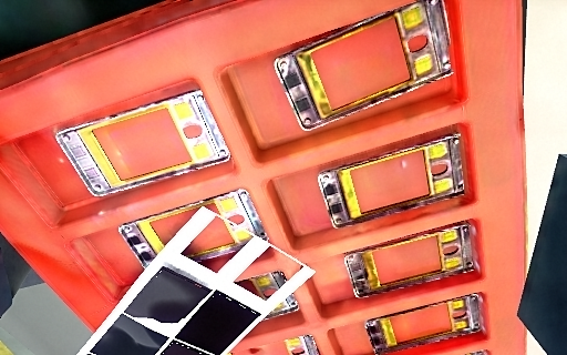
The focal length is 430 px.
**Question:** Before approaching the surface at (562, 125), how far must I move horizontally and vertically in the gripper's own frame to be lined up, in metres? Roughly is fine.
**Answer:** To center the surface at (562, 125) on the tool axis, the gripper moves 0.21 m right and 0.05 m down.

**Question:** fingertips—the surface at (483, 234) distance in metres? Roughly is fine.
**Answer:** Around 0.28 m, I'd say.

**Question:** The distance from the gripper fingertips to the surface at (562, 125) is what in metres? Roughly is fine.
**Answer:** 0.33 m.

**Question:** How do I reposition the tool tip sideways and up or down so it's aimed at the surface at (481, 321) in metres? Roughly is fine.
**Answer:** Move the gripper 0.17 m right and 0.21 m down.

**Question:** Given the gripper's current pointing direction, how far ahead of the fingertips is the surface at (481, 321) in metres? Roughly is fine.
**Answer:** About 0.24 m, forward only.

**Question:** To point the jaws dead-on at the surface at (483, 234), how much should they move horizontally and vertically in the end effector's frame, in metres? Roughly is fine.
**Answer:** The alignment correction needed for the surface at (483, 234) in gripper coordinates is 0.14 m right and 0.11 m down.

